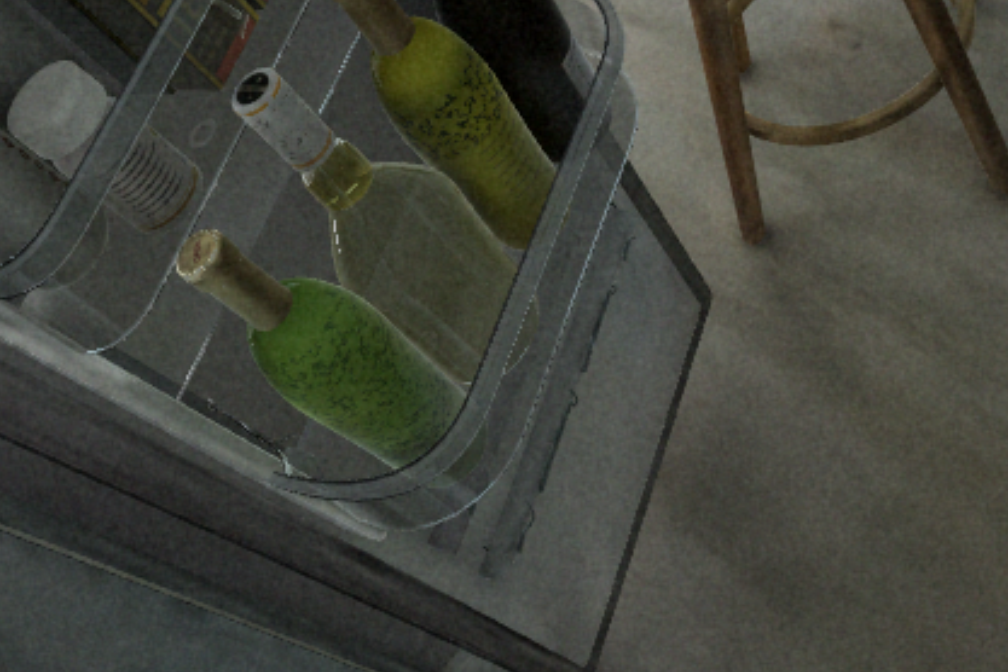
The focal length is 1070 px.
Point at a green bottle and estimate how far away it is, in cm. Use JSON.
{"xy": [395, 402], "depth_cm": 60.9}
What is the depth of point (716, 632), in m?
1.20
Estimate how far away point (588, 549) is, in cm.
107.4
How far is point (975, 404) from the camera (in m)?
1.18
